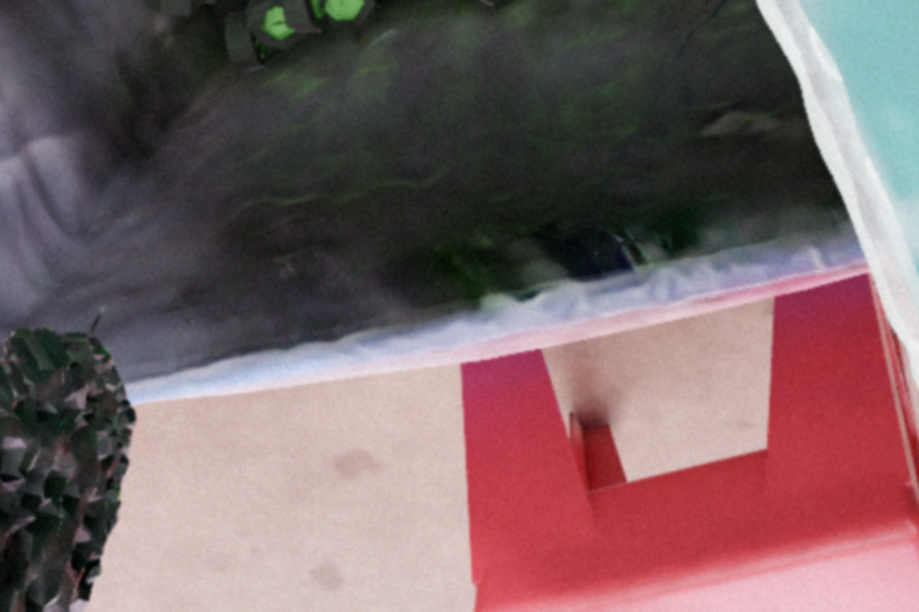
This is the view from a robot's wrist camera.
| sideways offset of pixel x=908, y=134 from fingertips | 51 millimeters to the right |
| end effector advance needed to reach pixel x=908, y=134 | 64 millimeters |
